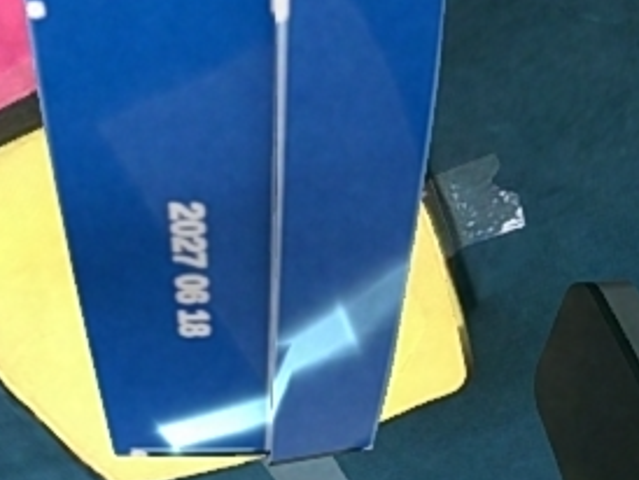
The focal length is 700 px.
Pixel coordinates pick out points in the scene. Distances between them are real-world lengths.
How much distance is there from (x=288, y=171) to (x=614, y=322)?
0.045 metres

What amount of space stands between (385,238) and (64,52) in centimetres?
5.2

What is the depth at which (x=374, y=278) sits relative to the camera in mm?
106

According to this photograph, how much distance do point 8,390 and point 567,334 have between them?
43.1cm

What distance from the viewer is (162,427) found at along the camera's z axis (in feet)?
0.411

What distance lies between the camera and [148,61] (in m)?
0.081

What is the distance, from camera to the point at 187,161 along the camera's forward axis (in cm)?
9.0

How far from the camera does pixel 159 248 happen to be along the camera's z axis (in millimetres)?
99

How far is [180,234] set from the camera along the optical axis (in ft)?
0.320

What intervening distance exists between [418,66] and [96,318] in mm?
62

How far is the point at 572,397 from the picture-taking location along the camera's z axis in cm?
8.1

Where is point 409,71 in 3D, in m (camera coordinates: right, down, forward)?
(0.012, -0.021, 0.086)

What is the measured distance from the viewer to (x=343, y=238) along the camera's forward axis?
0.328 feet

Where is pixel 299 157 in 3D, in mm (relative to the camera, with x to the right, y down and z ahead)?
(-3, -11, 90)

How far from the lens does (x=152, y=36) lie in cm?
7.9

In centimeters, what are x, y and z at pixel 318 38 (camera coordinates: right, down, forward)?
(0.0, -2.4, 8.0)
